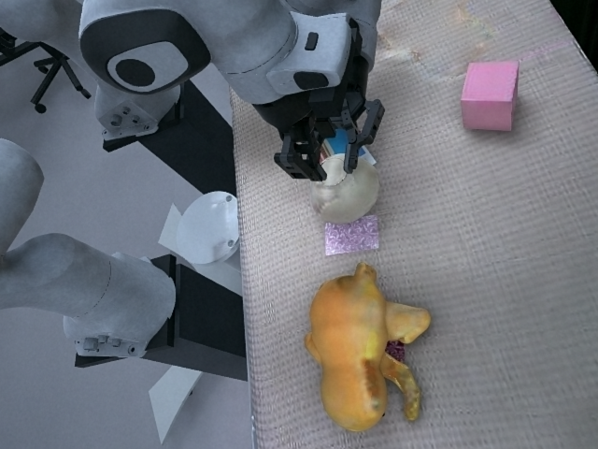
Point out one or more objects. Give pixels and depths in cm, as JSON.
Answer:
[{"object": "pink cube", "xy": [481, 87], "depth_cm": 64.5}, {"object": "yellow plush toy", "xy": [353, 355], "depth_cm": 54.8}]

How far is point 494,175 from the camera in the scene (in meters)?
0.66

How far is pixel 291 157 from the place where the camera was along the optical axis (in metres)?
0.49

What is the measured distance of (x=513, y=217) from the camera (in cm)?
62.4

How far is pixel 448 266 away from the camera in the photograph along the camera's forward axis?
0.63 meters

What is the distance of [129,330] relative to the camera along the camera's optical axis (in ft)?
2.37

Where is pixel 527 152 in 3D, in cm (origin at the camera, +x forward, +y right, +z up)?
(65.4, 33.9, 10.7)

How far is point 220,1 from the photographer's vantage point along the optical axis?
0.34m

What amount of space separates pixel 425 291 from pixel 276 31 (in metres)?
0.41

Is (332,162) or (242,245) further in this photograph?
(242,245)

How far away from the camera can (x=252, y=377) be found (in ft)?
2.23

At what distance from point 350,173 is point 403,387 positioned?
0.969ft

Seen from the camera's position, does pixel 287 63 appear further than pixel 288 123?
No

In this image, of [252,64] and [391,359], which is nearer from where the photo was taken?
[252,64]

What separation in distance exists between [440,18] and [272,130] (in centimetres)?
37.7

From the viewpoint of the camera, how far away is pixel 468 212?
652 millimetres

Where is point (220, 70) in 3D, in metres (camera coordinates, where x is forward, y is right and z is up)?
(0.418, -0.074, 0.146)

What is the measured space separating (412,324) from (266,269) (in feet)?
0.88
